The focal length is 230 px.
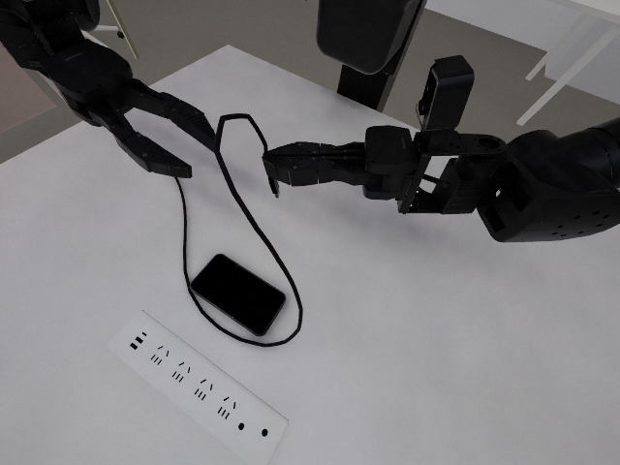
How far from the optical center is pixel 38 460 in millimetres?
279

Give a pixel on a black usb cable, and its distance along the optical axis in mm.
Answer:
[263, 235], 223 mm

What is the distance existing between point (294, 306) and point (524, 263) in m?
0.498

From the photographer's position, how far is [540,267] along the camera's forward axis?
48.5 cm

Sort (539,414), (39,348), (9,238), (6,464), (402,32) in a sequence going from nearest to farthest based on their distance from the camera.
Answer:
1. (6,464)
2. (39,348)
3. (539,414)
4. (9,238)
5. (402,32)

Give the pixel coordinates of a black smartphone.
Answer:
[265, 302]

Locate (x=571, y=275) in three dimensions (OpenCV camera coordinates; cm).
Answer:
(55.5, 9.2, 48.4)

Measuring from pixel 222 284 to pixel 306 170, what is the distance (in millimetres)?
244

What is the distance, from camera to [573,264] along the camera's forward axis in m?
0.498

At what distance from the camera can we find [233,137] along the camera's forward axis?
1.884 ft

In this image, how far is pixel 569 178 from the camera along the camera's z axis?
23.3 centimetres

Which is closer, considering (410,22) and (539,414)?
(539,414)

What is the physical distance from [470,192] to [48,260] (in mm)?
658

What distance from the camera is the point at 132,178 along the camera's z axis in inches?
19.09

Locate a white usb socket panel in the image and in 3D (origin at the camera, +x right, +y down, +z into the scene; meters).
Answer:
(252, 424), at (-0.079, 0.264, 0.313)

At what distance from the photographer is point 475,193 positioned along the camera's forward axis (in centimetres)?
27.5

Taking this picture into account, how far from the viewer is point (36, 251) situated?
0.395m

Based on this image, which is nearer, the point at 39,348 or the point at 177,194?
the point at 39,348

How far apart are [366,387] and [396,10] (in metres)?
0.653

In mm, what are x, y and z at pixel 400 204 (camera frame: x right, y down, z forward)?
(123, -38, 311)
